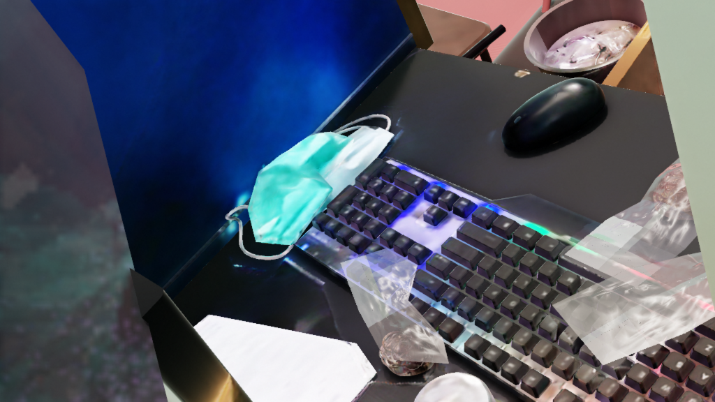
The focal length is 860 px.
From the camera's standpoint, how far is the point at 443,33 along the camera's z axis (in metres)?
1.75

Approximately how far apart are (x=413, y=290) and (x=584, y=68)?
731 millimetres

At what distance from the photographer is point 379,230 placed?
0.78 m

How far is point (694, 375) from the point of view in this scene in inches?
21.76

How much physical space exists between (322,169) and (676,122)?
0.64m

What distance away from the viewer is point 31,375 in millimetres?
260

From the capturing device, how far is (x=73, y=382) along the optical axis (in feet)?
0.94

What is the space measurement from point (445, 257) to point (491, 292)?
7.1 centimetres

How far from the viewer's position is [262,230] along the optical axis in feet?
2.70

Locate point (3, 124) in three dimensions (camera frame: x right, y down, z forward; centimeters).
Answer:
(-15.6, -3.4, 37.9)

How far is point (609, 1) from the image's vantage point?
1.44 m

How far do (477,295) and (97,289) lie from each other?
0.37 m

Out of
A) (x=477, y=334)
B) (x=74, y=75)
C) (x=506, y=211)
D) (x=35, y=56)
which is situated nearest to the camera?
(x=35, y=56)

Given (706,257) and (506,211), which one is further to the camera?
(506,211)

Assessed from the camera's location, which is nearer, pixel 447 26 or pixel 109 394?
pixel 109 394

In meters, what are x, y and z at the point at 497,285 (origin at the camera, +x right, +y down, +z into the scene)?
(0.111, 0.067, 0.684)

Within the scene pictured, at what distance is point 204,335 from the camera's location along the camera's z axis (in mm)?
788
